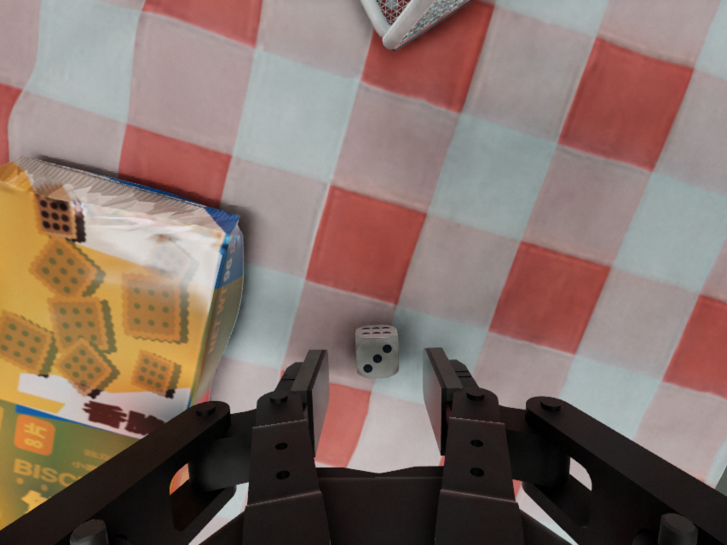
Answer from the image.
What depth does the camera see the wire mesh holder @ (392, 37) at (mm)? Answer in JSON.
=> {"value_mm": 141}
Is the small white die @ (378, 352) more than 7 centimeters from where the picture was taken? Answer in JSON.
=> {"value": true}
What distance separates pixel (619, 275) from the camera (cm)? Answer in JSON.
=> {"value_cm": 17}
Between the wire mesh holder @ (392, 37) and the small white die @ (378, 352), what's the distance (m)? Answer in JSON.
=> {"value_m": 0.12}
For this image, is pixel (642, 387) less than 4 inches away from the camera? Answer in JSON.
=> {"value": false}
